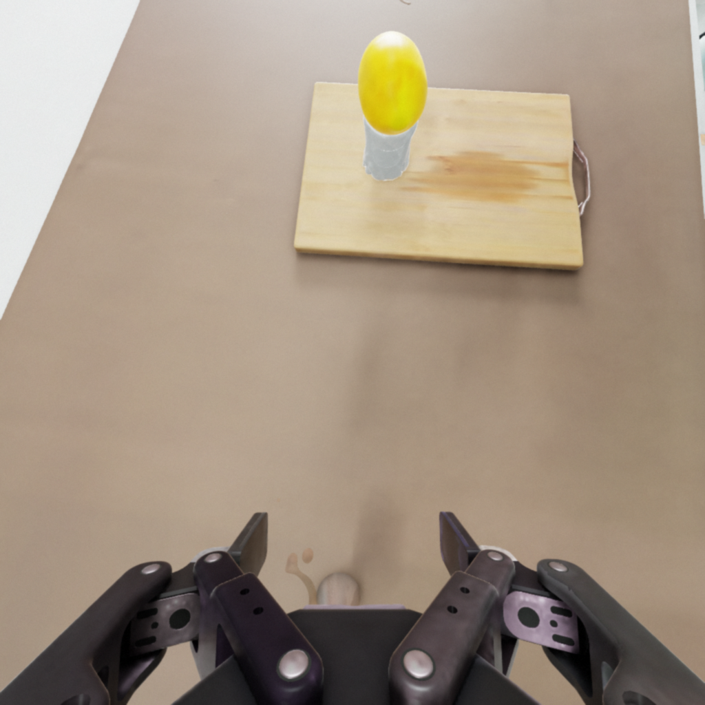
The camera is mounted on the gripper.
The distance separating pixel column 331, row 153 and the wooden cutting board at column 519, row 158 is roughly 230 mm.
Along the camera's viewing axis, the yellow lemon at column 392, row 88 is 252 mm out.
Comparing how far the wooden cutting board at column 519, row 158 and pixel column 368, row 38 are from the camera, the farther is pixel column 368, row 38.
Measured from the camera, the closer of pixel column 331, row 153 and pixel column 609, row 621 is pixel column 609, row 621.
From where the picture was taken, pixel column 7, row 459 is about 306 mm away.
In camera coordinates, pixel column 136, row 586 has a depth of 89 mm.
Measured from the camera, the closer of pixel column 228, row 123 and pixel column 265, row 405 is pixel column 265, row 405.
